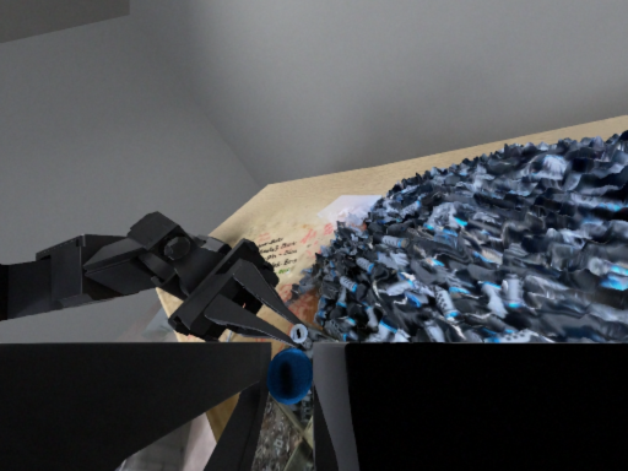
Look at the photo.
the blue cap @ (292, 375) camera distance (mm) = 65
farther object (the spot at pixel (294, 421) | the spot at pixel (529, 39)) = spot at pixel (529, 39)
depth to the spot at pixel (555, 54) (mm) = 1026
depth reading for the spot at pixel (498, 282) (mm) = 198
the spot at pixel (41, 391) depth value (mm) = 13
